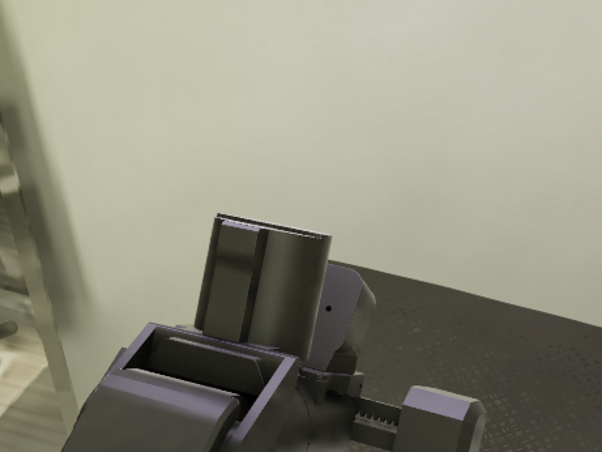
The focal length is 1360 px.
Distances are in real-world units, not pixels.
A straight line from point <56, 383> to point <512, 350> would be 3 feet long.
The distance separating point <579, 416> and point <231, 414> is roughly 2 feet.
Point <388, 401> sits 4 feet from the camera.
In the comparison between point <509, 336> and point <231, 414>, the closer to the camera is point <231, 414>.
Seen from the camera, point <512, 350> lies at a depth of 4 feet.
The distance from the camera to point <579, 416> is 4 feet.
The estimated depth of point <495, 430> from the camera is 4 feet.
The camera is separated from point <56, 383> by 7 feet.
